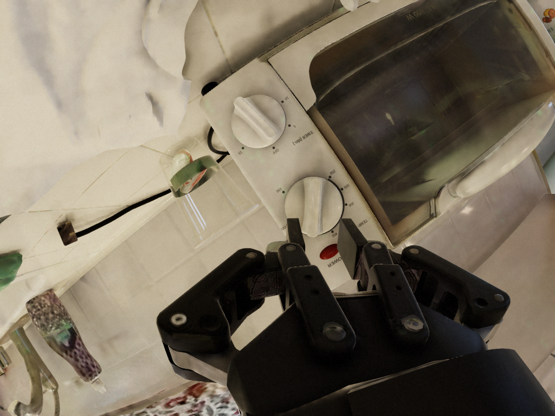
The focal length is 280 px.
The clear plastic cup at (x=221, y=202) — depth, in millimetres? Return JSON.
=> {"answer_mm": 285}
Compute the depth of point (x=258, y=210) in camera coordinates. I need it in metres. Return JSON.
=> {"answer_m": 0.486}
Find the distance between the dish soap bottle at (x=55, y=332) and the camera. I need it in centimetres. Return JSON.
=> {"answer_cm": 39.4}
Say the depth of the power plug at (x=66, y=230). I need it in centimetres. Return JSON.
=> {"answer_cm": 25.1}
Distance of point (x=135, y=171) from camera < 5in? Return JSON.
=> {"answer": false}
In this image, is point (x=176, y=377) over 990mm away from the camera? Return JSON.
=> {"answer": false}
